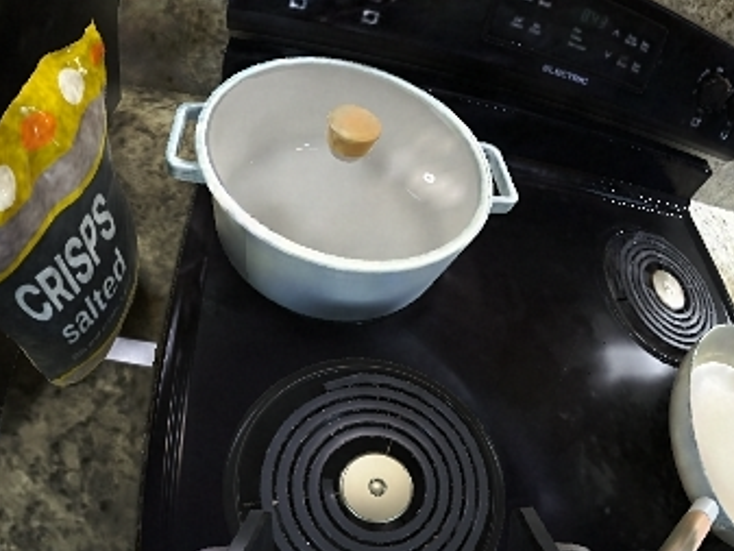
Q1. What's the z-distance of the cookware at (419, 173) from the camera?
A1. 38.9 centimetres

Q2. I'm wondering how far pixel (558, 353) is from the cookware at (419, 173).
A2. 24.7 centimetres

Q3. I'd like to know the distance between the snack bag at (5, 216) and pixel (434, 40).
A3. 42.0 centimetres

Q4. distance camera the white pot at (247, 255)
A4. 36.9 centimetres

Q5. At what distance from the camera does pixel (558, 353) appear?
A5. 48.3 centimetres

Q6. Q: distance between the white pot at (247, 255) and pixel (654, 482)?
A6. 45.2 centimetres

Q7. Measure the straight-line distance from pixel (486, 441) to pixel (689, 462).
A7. 20.9 centimetres

